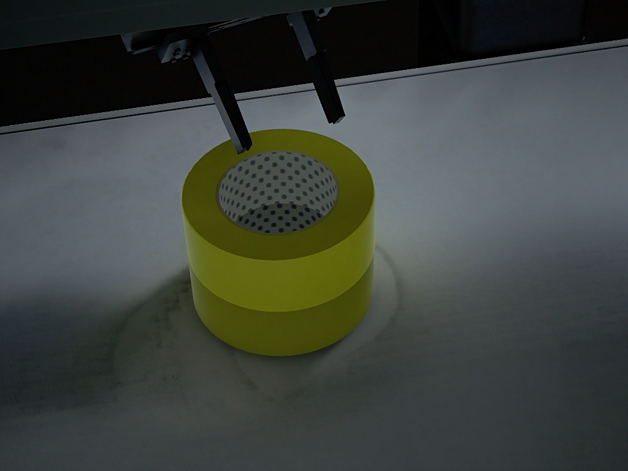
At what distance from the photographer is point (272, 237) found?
2.843 ft

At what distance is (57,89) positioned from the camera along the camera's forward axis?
263.9 cm

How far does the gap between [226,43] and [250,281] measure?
190.5cm

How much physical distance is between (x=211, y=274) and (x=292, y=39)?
1.89 metres

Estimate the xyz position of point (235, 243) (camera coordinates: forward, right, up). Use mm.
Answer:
(864, -48, -5)

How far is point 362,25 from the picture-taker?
275.2cm

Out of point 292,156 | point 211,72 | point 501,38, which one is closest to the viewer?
point 211,72

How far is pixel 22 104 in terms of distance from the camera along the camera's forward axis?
8.561ft

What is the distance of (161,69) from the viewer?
8.765ft

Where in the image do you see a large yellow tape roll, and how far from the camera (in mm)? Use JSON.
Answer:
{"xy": [287, 267], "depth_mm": 856}

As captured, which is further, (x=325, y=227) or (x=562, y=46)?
(x=562, y=46)

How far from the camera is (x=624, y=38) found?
8.853 ft

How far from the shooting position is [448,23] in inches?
59.14

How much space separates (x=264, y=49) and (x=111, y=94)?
31.2cm

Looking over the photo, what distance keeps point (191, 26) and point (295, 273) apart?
0.546 feet

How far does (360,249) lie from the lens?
0.88 metres

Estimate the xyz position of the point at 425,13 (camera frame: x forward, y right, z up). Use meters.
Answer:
(1.559, 0.125, 0.248)
